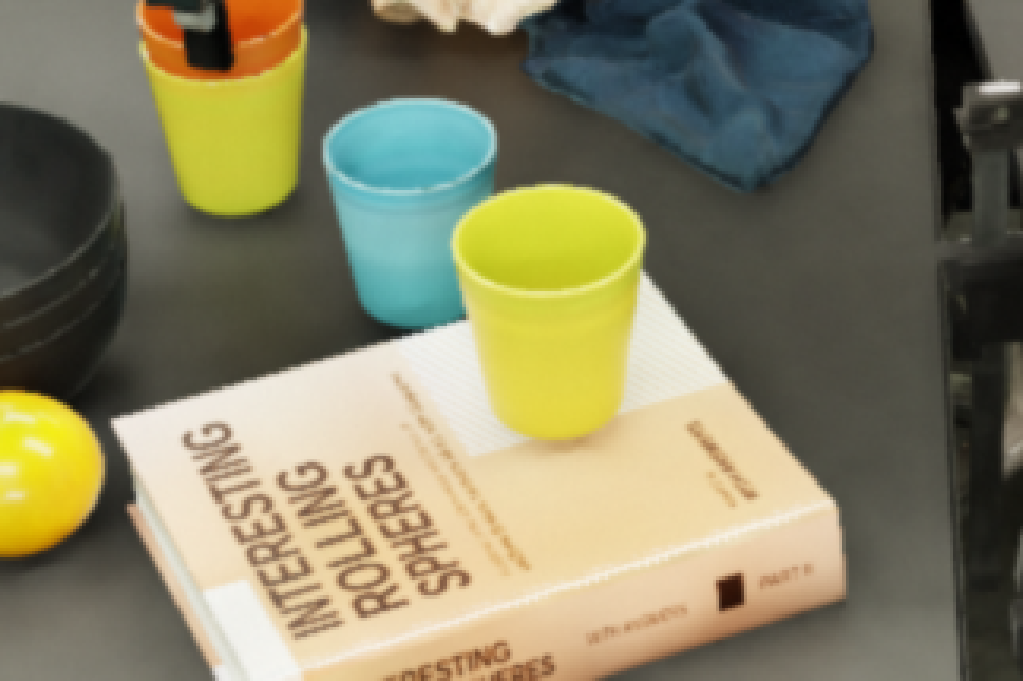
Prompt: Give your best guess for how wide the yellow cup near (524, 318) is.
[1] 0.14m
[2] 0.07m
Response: [2]

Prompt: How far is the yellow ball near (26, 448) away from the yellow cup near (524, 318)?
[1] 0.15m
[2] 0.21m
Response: [2]

